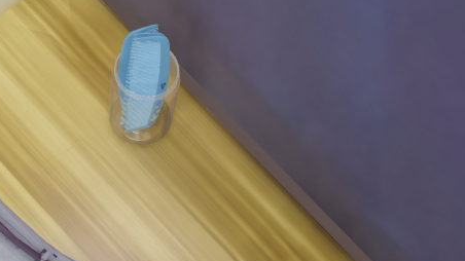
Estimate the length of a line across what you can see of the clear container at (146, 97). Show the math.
Actual size ≈ 8.9 cm
Edges: (110, 95), (176, 99)
Size in the image = sqrt((176 - 110)^2 + (99 - 95)^2) = 66 px
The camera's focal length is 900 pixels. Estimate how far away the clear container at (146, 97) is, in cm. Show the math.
Depth = focal length * actual size / size in the image = 900 * 8.9 / 66 = 121.4 cm
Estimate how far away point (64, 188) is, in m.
1.259
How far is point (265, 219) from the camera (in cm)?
128.5
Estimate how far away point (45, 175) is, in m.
1.262
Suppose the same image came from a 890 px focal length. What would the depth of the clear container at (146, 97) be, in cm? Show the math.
Depth = focal length * actual size / size in the image = 890 * 8.9 / 66 = 120.0 cm
